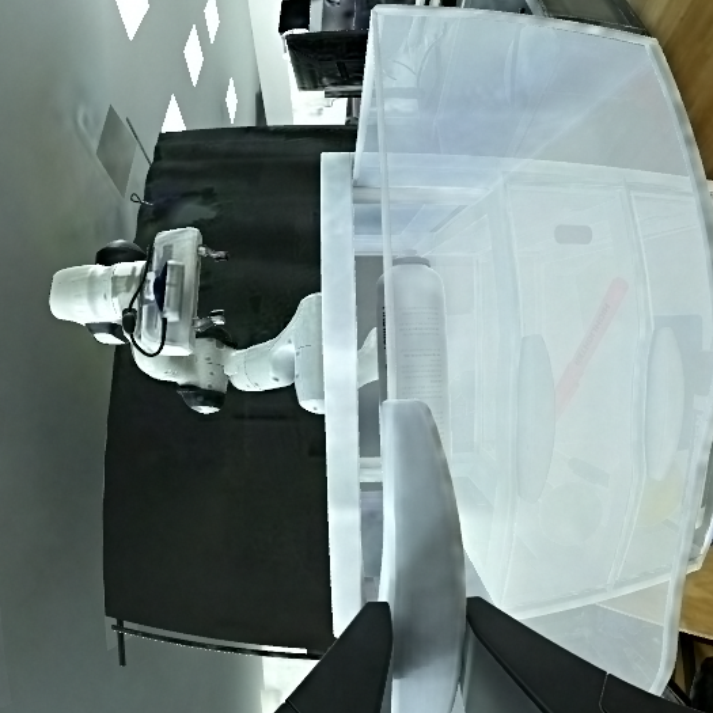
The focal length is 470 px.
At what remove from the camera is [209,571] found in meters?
1.14

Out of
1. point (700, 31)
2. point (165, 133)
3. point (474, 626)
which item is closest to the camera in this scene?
point (474, 626)

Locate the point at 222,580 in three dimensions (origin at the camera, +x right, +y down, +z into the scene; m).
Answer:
(-0.352, 0.601, 1.132)

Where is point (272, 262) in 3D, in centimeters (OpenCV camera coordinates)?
(-25.6, -28.1, 139.7)

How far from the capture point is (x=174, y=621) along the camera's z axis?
109.1cm

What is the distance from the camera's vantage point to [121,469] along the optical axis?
1.20 meters

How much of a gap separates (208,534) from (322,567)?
31.0cm

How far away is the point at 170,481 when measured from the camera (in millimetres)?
1202

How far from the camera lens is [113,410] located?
4.098 feet

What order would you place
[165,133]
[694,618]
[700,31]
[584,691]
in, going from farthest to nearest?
[165,133], [694,618], [700,31], [584,691]

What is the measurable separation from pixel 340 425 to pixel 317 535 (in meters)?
1.06

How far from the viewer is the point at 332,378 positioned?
0.713 ft

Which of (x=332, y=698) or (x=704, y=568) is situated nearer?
(x=332, y=698)

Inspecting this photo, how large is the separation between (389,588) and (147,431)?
1315mm

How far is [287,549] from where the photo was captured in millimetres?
1166

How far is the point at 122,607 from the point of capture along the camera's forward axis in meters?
1.09

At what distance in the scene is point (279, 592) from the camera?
113.0cm

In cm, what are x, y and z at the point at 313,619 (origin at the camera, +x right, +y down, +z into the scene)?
(-11.4, 69.5, 111.4)

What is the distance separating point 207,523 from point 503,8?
1.29m

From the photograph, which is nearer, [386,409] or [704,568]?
[386,409]

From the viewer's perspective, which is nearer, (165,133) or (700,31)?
(700,31)

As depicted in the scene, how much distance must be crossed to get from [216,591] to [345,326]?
1.17m

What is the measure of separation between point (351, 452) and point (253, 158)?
1604mm
